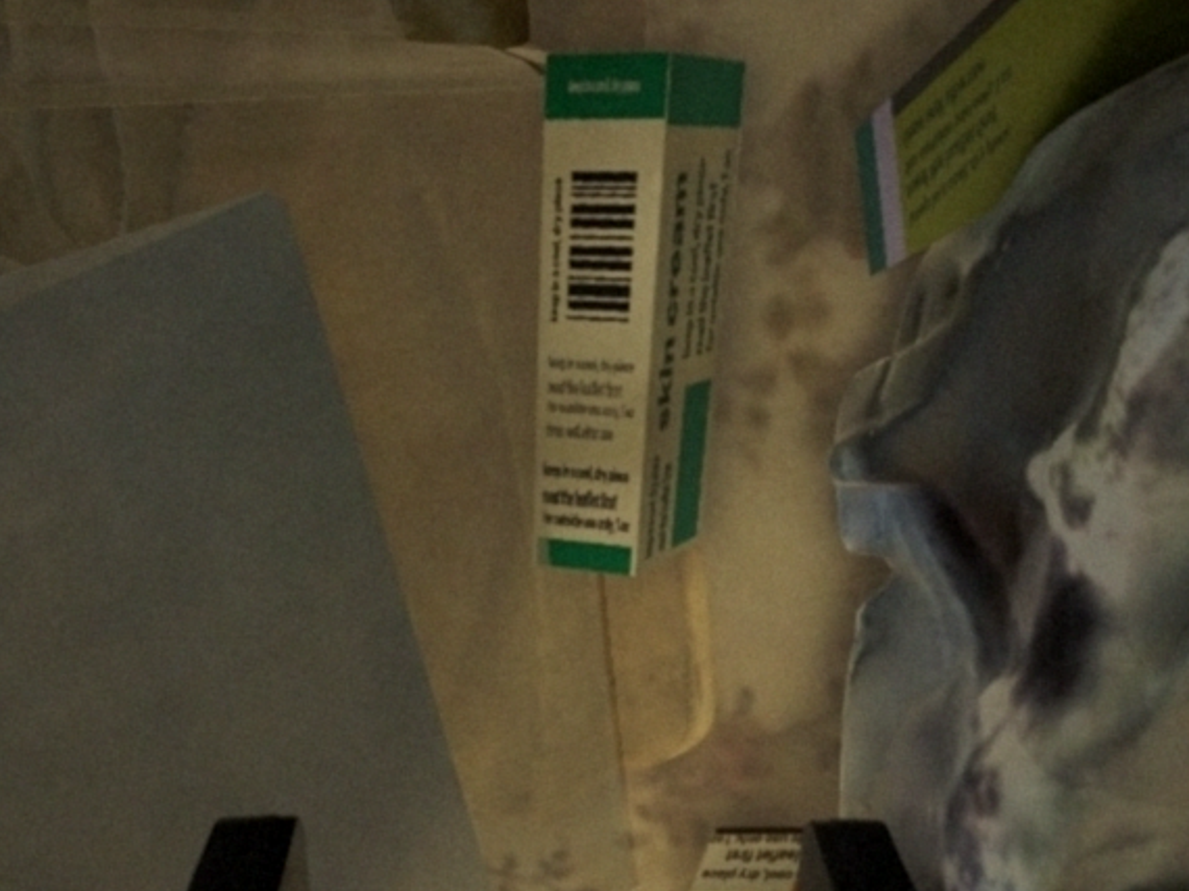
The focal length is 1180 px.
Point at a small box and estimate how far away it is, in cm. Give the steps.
Location: (603, 357)
Endpoints: (631, 575), (645, 52)
Span in the image = √((645 - 631)² + (575 - 52)²) = 523 px
Real span ≈ 10.2 cm
Depth = focal length × real span / span in the image = 1180 × 10.2 / 523 = 23.0 cm
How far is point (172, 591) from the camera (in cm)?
15.4
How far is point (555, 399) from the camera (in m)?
0.247
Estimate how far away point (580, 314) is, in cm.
23.8
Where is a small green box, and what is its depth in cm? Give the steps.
Location: (908, 180)
Endpoints: (959, 31), (1044, 137)
Span in the image = √((1044 - 959)² + (137 - 31)²) = 136 px
Real span ≈ 2.3 cm
Depth = focal length × real span / span in the image = 1180 × 2.3 / 136 = 20.0 cm
